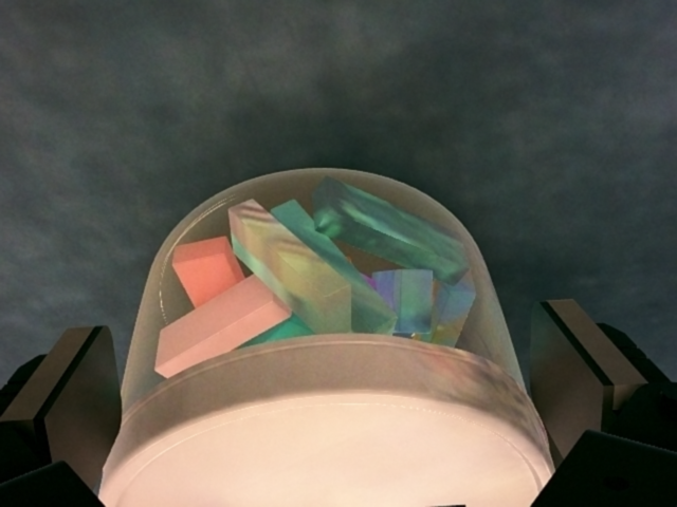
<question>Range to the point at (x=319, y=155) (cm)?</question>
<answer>Maybe 19.2cm.</answer>
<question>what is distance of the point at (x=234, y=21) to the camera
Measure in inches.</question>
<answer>6.6in, roughly.</answer>
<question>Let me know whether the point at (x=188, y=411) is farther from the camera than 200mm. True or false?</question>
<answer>False.</answer>
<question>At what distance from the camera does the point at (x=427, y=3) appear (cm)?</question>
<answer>Roughly 16.6cm from the viewpoint.</answer>
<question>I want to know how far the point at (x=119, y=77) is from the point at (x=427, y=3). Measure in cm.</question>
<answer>I get 7.0cm.</answer>
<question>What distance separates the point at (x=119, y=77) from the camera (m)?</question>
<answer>Its depth is about 0.174m.</answer>
